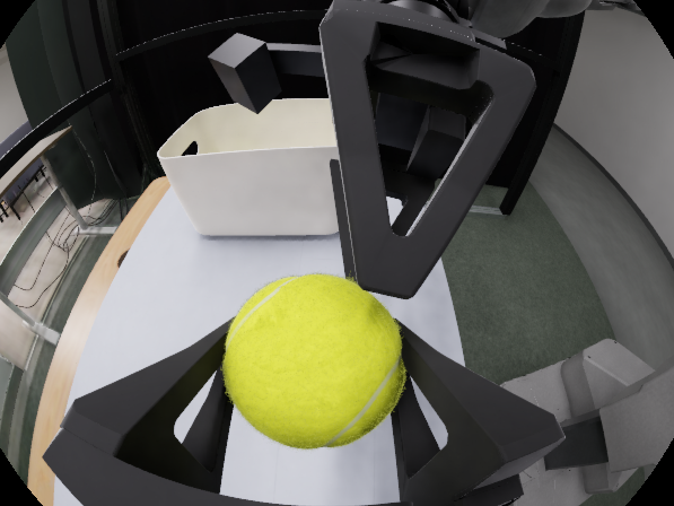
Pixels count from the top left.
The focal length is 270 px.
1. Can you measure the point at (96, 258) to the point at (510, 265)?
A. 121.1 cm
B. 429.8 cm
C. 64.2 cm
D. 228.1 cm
D
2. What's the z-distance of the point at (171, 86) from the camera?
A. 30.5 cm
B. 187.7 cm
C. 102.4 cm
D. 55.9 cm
C
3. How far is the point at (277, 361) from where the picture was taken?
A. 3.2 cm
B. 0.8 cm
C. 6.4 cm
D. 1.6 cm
C
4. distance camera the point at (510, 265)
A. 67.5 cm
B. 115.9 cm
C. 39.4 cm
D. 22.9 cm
B
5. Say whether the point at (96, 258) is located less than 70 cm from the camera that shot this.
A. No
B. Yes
A
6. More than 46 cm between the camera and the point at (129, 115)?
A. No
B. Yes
B
